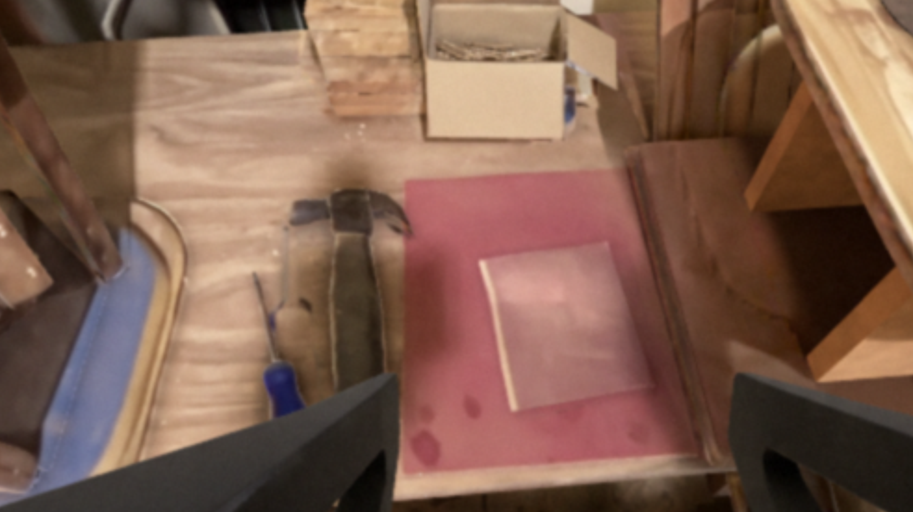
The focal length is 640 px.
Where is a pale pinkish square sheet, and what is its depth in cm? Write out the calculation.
Position in the image: (546, 295)
Opposite edges: (550, 248), (582, 398)
Span in the image = √((582 − 550)² + (398 − 248)²) = 153 px
Physical span ≈ 13.5 cm
Distance from the camera = focal length × physical span ÷ span in the image = 640 × 13.5 ÷ 153 = 56.5 cm
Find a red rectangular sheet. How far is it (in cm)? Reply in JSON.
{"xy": [440, 429], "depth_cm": 48.4}
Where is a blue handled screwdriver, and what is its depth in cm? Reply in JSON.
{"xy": [286, 403], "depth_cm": 47.4}
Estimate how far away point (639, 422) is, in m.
0.487
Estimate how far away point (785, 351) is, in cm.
48.8
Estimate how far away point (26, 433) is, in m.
0.428
